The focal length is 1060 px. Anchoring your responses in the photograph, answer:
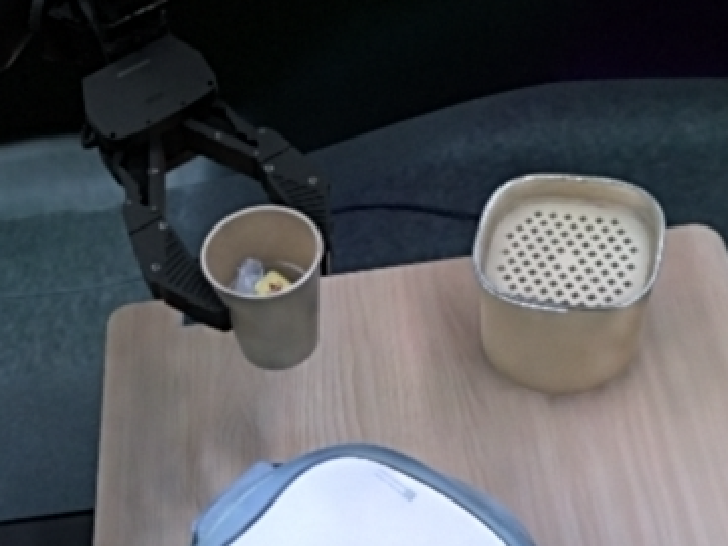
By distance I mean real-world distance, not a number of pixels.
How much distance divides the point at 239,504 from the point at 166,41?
0.953ft

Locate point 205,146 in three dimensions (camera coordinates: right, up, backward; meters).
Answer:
(-0.099, 0.079, -0.665)

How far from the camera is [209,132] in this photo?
654mm

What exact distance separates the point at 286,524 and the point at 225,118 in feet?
0.845

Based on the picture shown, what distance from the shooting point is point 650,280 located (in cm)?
89.0

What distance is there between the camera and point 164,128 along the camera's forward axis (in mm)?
649

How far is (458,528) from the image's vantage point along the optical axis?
59.5 centimetres

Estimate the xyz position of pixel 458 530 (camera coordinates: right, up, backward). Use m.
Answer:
(0.053, -0.145, -0.594)

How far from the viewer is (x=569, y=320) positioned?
0.864 meters

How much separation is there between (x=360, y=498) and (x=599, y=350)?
34.9 centimetres

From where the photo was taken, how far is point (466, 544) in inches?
23.16

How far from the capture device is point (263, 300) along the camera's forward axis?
0.585m

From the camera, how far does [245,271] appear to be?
0.640 m

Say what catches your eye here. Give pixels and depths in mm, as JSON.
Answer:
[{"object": "beige strainer bucket", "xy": [567, 360], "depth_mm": 907}, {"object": "brown paper cup", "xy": [278, 342], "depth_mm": 622}, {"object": "perforated beige container", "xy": [575, 203], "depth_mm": 955}]
